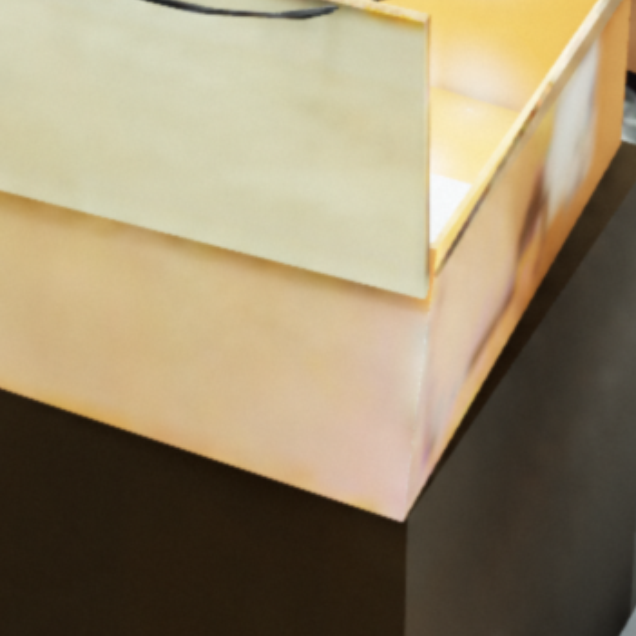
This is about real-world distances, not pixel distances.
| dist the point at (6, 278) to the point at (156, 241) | 0.1 meters |
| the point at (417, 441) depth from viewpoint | 2.7 meters |
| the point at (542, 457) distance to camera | 2.9 meters |
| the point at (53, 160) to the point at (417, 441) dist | 0.2 meters |
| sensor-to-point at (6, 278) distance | 2.8 meters |
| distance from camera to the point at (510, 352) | 2.8 meters |
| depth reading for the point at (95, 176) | 2.7 meters |
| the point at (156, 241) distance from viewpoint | 2.7 meters |
